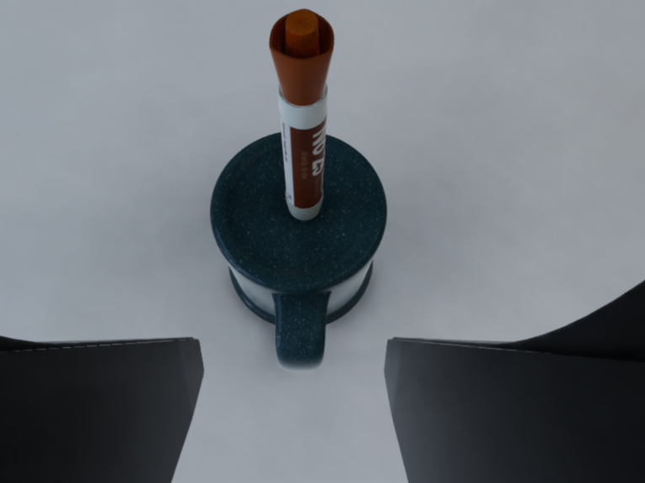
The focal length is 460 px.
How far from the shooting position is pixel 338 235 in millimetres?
247

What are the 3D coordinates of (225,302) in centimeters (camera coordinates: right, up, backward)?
(-6.9, -4.3, -32.6)

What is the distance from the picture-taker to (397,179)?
36.4 centimetres

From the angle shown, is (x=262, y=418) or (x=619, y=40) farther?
(x=619, y=40)

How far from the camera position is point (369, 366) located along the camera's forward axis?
0.31 meters

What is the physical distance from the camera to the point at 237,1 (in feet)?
1.39

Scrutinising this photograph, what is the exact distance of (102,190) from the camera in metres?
0.35

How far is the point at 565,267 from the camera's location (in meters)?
0.34

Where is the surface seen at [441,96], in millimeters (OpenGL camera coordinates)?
(100, 122, -392)

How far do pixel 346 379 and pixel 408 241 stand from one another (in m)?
0.11

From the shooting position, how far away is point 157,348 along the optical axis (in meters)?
0.08

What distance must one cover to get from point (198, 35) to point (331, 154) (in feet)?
0.74

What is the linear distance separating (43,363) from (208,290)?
28.4 cm

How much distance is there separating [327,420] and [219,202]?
0.16 metres

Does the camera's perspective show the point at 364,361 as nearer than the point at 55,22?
Yes

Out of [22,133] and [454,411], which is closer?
[454,411]

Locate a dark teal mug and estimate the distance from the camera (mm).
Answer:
(335, 269), 238 mm

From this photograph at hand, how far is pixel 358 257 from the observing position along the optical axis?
0.790ft
